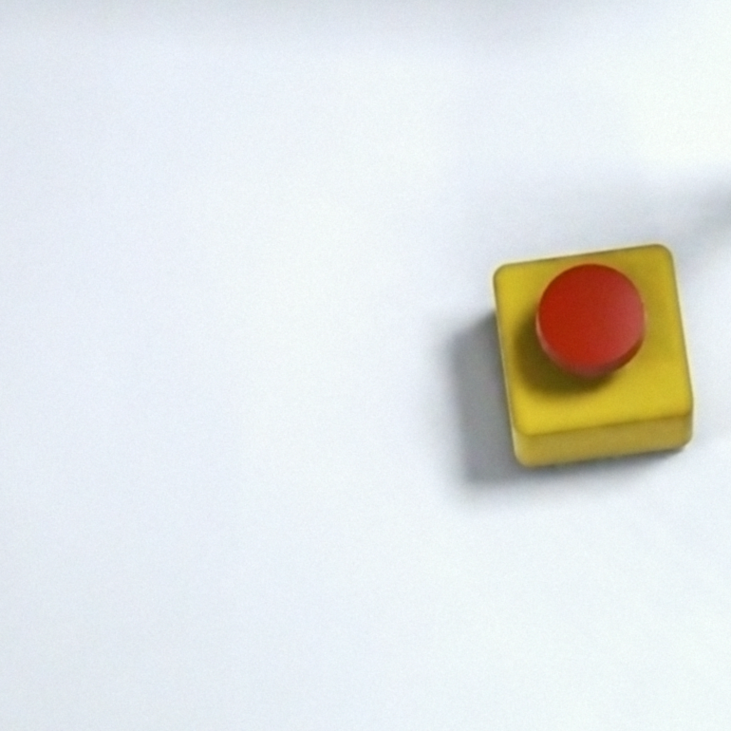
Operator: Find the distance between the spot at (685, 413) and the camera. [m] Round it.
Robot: 1.8 m
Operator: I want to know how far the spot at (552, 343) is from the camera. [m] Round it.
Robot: 1.8 m
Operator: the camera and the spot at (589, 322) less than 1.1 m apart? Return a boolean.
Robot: false
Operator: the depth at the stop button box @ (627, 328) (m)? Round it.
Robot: 1.8 m
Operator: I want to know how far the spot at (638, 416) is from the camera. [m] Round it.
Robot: 1.8 m
